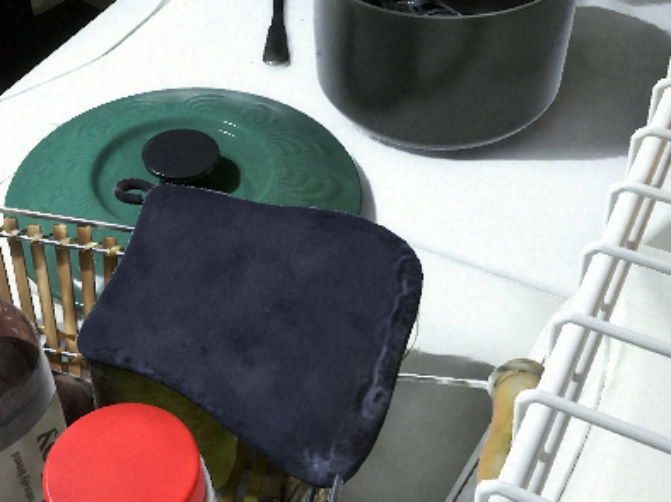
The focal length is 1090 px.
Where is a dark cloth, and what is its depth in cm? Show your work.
Pixel: (222, 277)
Endpoints: (100, 292), (400, 367)
Span in the image = √((400 - 100)² + (367 - 292)²) = 309 px
Actual span ≈ 15.7 cm
Distance = focal length × actual span / span in the image = 1090 × 15.7 / 309 = 55.4 cm
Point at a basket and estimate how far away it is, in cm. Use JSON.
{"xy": [62, 262], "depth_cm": 61.9}
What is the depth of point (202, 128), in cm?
77.6
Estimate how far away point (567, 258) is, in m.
0.687
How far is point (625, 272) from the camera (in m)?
0.289
